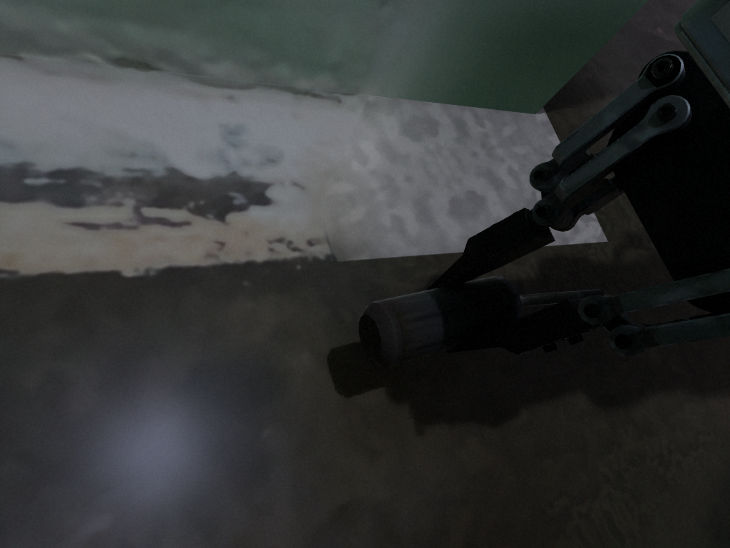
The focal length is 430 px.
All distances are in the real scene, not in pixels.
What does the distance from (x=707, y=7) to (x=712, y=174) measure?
0.064 metres

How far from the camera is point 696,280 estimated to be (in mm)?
122

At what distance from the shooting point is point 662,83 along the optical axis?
0.135 meters

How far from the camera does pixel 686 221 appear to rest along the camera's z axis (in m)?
0.129

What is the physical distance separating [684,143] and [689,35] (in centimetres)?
6.0

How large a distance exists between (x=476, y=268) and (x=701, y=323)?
0.253 ft

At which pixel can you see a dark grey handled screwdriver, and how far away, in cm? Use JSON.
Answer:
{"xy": [401, 325], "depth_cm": 16.7}

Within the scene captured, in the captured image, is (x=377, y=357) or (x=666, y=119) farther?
(x=377, y=357)

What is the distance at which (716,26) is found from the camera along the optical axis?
0.077 metres

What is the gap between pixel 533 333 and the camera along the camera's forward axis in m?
0.160

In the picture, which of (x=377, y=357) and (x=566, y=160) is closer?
(x=566, y=160)

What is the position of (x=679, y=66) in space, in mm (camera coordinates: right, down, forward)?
(96, -63, 131)

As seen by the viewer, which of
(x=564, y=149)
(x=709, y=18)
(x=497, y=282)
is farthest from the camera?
(x=497, y=282)

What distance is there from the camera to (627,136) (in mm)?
134

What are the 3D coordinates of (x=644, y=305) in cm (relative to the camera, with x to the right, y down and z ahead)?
(8.5, 1.0, 13.0)

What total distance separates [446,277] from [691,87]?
0.342 ft

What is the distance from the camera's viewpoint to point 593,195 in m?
0.162

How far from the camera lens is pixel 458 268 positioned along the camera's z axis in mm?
184
